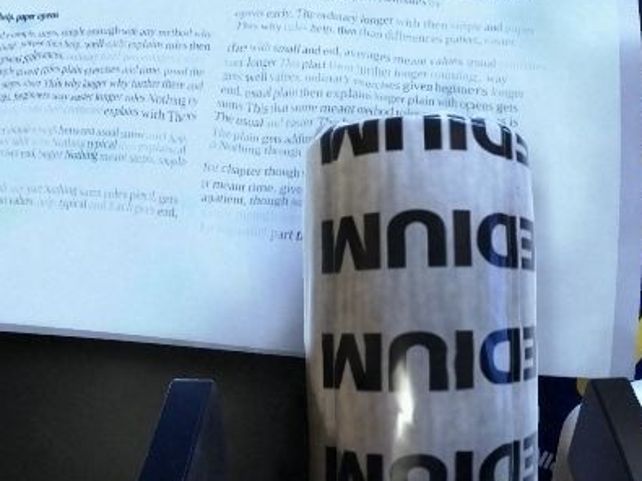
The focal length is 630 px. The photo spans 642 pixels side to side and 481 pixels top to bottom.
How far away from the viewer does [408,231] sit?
111mm

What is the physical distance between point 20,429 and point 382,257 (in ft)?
0.41

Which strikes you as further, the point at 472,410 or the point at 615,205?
the point at 615,205

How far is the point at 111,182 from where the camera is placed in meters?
0.17

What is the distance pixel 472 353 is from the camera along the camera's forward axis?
107 millimetres

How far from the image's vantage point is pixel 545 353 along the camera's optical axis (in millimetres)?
148

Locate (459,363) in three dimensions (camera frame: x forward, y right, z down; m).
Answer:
(0.107, 0.024, 0.021)

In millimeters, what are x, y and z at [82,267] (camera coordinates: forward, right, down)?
(168, -67, 7)

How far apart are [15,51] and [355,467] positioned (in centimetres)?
16.2

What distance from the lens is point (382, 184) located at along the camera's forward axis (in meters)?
0.11

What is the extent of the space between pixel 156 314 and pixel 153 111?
57 mm

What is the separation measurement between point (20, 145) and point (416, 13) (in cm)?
12.2

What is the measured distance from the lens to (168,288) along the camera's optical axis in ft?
0.54

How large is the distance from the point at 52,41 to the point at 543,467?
189mm

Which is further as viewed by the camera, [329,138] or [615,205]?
[615,205]

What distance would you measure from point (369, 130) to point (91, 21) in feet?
0.37

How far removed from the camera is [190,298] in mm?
163

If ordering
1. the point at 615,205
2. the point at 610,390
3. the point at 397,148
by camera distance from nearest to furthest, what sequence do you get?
the point at 610,390, the point at 397,148, the point at 615,205

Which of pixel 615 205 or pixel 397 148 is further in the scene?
pixel 615 205

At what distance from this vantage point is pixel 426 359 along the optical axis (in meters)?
0.11

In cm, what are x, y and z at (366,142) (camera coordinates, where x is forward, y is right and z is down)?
(11.6, 0.8, -1.8)

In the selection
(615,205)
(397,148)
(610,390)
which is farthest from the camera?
(615,205)

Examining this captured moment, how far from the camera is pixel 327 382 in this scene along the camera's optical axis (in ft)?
0.38
